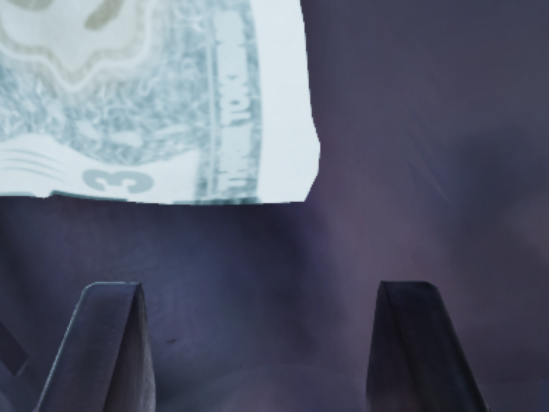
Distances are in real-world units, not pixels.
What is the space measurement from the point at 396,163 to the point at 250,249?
0.035 meters

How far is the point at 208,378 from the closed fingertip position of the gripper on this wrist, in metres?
0.056

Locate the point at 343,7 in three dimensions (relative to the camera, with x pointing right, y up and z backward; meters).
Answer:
(0.010, 0.028, -0.093)

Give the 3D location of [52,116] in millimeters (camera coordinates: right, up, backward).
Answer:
(-33, 13, -94)

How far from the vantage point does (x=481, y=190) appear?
10.7 centimetres

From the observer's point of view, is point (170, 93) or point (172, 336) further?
point (172, 336)

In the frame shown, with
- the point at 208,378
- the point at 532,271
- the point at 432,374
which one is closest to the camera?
the point at 432,374

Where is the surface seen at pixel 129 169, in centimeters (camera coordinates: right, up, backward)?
(-2.2, 0.6, -9.7)

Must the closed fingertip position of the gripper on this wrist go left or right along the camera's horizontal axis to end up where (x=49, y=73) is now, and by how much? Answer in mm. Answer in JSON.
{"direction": "left", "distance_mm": 30}

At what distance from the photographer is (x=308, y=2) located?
0.302ft

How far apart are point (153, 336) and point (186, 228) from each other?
0.076 ft

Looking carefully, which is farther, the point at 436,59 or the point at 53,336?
the point at 53,336

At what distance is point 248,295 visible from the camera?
0.423 feet

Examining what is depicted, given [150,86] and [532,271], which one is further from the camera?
[532,271]

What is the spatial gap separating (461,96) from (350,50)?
19 mm

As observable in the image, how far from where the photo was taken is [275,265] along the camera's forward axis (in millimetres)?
123

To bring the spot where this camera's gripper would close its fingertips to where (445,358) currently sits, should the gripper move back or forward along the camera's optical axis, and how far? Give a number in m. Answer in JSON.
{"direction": "back", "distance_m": 0.019}

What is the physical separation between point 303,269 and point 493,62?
0.049m

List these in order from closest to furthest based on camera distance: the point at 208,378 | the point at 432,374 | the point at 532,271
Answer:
the point at 432,374, the point at 532,271, the point at 208,378

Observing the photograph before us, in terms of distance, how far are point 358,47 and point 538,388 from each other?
7.7 centimetres

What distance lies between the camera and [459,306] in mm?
117

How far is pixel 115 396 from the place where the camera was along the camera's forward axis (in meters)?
0.062

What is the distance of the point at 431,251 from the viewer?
0.111 m

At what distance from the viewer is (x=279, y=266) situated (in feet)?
0.404

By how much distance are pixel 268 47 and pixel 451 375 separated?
0.155ft

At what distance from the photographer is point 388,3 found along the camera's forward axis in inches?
3.66

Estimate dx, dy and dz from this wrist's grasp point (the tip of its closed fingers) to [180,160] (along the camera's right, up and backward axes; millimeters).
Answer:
(-12, 24, -12)
